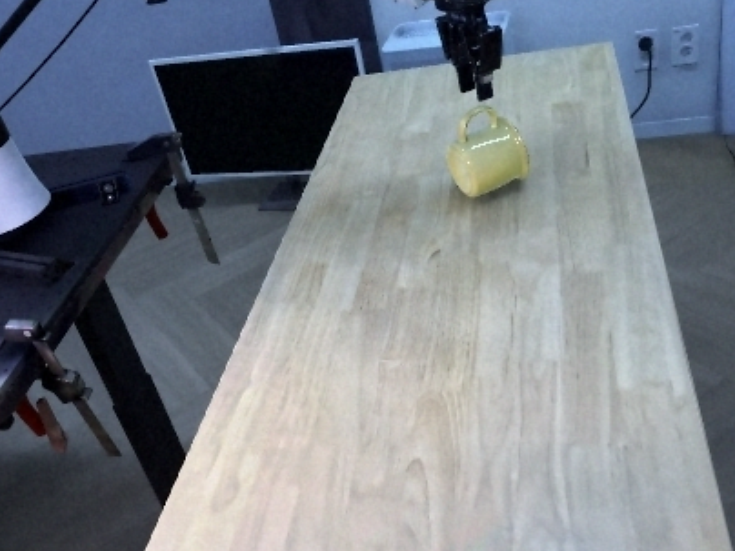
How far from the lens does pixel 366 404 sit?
85.9cm

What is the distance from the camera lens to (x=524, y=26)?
8.362 feet

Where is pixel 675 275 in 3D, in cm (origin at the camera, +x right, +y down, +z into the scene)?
(77.6, 0.1, 206.1)

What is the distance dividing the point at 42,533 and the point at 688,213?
1849 mm

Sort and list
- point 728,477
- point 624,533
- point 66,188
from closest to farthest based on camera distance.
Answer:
point 624,533
point 66,188
point 728,477

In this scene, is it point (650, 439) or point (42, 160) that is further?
point (42, 160)

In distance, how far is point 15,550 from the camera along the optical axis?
1708 millimetres

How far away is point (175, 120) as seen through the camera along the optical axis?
8.747ft

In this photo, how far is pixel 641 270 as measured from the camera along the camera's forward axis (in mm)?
964

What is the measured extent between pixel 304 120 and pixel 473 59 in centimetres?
149.8

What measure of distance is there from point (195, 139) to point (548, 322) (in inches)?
78.71

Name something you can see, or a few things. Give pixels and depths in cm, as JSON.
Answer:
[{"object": "yellow cup", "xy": [497, 159], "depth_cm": 113.0}]

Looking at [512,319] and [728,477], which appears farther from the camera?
[728,477]

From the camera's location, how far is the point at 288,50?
94.21 inches

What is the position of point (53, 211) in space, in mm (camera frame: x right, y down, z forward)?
(-491, -99, 1245)

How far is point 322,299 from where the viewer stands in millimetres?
1039

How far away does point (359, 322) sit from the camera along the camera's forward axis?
98.2cm

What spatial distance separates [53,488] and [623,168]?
144.5cm
